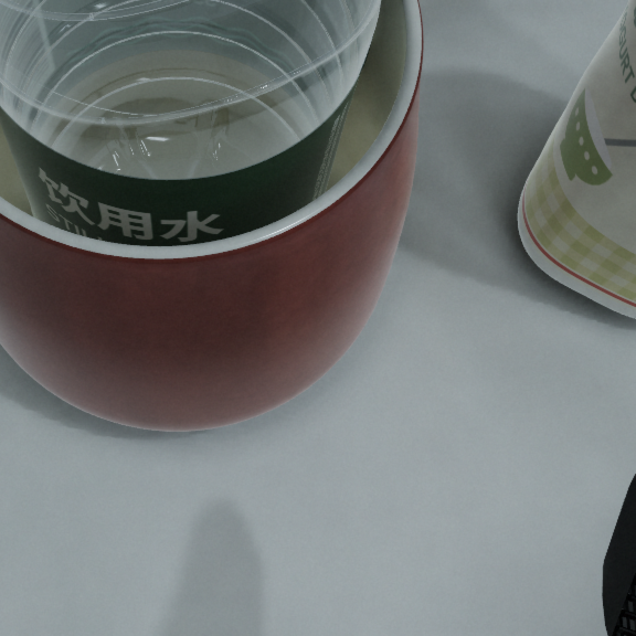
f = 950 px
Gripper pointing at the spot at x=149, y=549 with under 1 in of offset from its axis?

nope

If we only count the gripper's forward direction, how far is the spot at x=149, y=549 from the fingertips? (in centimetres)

approx. 7.0 cm

